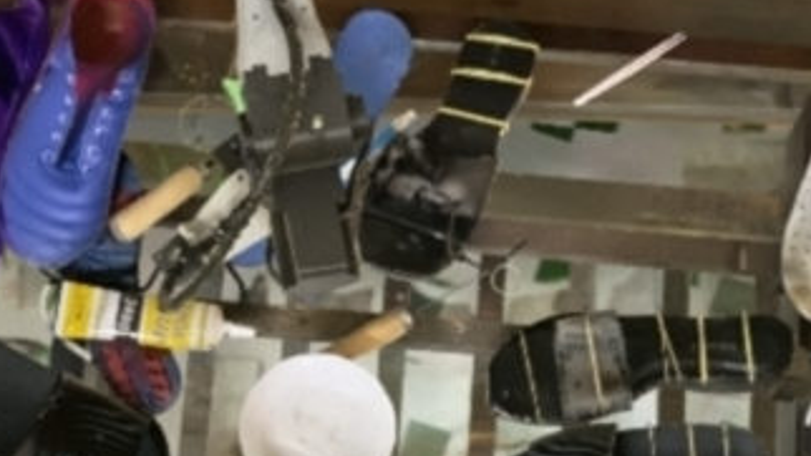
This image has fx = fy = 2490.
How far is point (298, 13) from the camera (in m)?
1.674
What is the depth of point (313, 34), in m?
1.676
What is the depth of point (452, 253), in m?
1.982
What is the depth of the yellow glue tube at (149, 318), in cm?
196.5
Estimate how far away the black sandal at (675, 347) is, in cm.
198.2
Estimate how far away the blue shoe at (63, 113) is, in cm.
196.3
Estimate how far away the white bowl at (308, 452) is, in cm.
191.2
